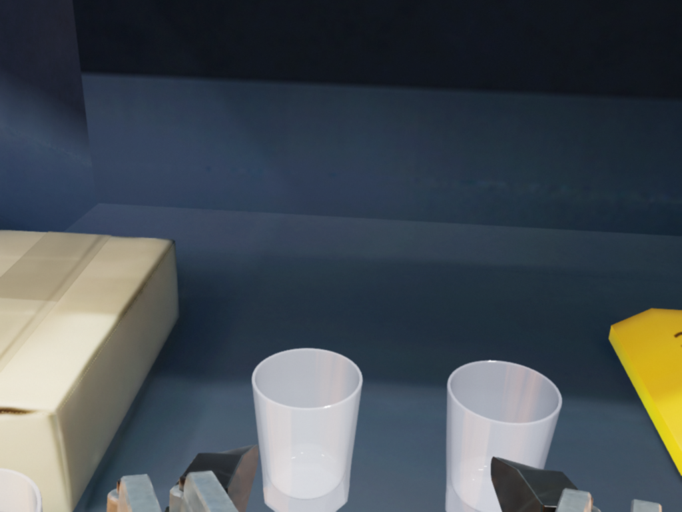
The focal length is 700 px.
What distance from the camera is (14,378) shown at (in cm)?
33.3

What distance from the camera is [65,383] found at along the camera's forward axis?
0.33 metres

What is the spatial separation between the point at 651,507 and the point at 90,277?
1.206ft

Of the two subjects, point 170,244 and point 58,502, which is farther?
point 170,244

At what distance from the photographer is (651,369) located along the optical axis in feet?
1.45

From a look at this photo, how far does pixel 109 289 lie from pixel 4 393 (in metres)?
0.11

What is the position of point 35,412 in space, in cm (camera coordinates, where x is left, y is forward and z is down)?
(13.6, 31.2, 6.9)

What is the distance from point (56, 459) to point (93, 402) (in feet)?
0.13

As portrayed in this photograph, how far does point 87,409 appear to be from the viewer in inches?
13.67

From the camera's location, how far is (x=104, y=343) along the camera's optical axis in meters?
0.37

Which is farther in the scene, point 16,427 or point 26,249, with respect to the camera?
point 26,249

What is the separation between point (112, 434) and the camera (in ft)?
1.27

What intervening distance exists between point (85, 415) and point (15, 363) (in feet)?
0.14

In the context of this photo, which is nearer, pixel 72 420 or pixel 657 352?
pixel 72 420

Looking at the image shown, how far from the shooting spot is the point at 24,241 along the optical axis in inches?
18.85

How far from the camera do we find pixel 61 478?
1.069 ft

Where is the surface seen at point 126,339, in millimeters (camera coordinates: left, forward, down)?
(122, 401, 48)

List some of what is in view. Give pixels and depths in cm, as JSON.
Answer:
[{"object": "small clear glass", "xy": [288, 424], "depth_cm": 30.6}]
